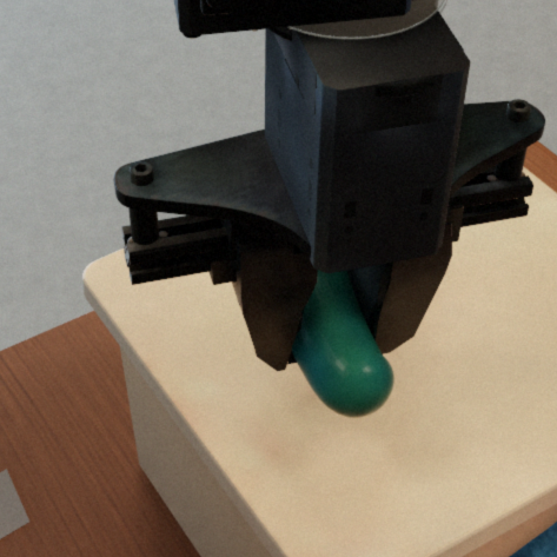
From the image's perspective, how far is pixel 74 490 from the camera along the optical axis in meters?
0.447

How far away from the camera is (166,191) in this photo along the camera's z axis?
0.267m

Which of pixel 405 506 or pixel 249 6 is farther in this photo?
pixel 405 506

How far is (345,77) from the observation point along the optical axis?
0.739ft

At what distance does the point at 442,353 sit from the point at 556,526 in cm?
6.3

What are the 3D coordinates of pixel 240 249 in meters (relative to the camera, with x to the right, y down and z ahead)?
(-0.009, -0.007, 0.276)

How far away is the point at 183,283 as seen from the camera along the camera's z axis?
381 millimetres

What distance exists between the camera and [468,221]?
0.300 metres

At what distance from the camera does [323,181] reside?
23.9 cm

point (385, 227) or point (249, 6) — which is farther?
point (385, 227)

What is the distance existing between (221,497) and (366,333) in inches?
3.61

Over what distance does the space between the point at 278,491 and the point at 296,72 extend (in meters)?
0.127

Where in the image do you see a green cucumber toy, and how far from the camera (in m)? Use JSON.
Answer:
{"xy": [320, 343], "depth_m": 0.301}

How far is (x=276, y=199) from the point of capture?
265 millimetres

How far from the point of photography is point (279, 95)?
0.850 feet

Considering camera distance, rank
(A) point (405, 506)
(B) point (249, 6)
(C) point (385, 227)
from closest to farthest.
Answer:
(B) point (249, 6), (C) point (385, 227), (A) point (405, 506)

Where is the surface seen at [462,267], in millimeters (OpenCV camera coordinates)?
(58, -3, 382)
